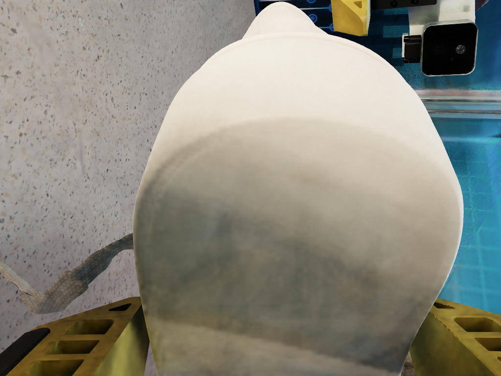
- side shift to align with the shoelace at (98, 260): left: 76mm
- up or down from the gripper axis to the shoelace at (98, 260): down
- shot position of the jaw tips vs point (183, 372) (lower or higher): higher
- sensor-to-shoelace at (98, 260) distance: 203mm
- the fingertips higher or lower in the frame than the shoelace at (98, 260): lower
